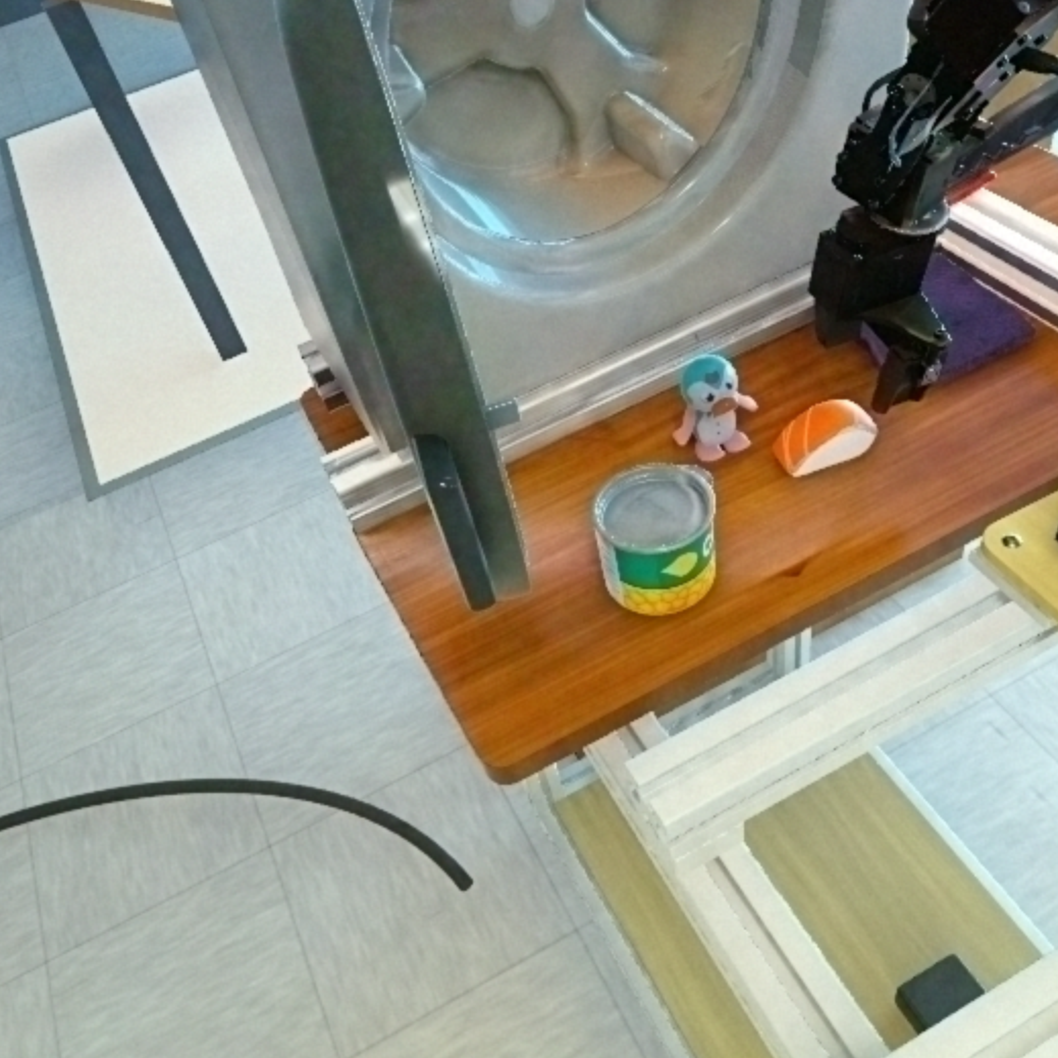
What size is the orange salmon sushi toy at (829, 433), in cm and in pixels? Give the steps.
Actual size ≈ 5.7 cm
Edges: (778, 459), (868, 415)
Apparent size = √((868 - 778)² + (459 - 415)²) = 100 px
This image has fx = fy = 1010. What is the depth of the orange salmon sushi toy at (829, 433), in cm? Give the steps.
Distance = focal length · actual size / apparent size = 1010 · 5.7 / 100 = 57.6 cm
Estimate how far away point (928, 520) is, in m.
0.571
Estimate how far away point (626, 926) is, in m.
1.061
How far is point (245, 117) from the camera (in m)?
0.472
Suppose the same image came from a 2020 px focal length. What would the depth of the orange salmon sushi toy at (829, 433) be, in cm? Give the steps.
Distance = focal length · actual size / apparent size = 2020 · 5.7 / 100 = 115.1 cm
